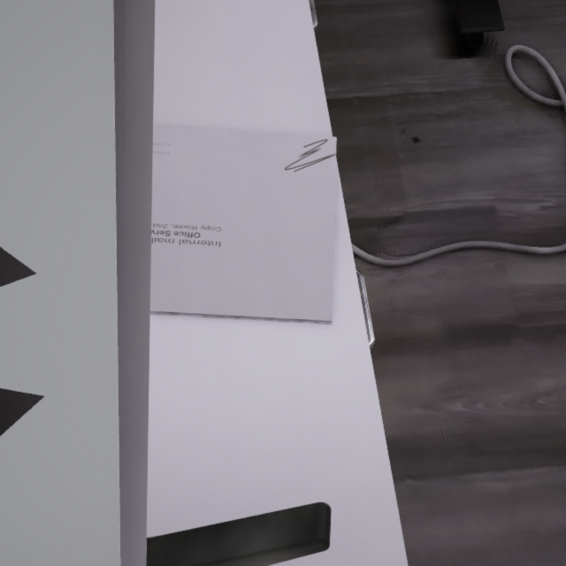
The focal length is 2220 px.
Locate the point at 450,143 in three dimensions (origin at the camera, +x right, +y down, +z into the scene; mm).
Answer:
(263, -219, 3482)

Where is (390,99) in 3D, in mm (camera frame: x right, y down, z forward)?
(171, -292, 3525)

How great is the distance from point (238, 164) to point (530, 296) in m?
1.08

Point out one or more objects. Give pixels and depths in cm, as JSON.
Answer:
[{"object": "power cord", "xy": [508, 247], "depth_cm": 336.5}]

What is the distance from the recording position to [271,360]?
7.251ft

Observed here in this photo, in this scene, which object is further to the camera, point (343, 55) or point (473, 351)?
point (343, 55)

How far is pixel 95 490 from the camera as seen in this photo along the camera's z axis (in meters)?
1.25

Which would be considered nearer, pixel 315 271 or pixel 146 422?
pixel 146 422

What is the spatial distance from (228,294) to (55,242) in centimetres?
120.6

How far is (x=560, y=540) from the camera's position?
10.162 ft

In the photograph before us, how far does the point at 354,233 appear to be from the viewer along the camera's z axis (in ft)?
11.07

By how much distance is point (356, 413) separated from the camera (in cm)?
218.1

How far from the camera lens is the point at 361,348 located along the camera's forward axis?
7.296 feet

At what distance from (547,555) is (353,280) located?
94.6 centimetres

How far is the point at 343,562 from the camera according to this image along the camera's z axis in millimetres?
2088

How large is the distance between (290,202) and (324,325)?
0.15m

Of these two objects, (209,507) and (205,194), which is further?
(205,194)

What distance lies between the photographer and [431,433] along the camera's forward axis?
3.18 meters
